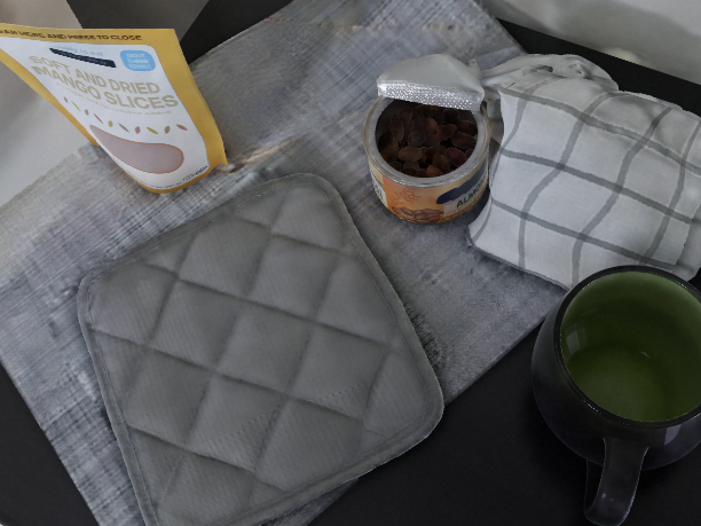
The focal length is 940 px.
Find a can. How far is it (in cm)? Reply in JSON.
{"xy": [420, 79], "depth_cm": 63.2}
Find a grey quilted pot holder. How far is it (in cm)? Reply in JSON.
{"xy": [281, 321], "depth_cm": 63.4}
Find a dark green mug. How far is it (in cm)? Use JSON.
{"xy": [658, 375], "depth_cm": 58.2}
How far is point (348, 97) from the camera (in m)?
0.72
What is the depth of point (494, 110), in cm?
64.2
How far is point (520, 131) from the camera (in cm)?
60.2
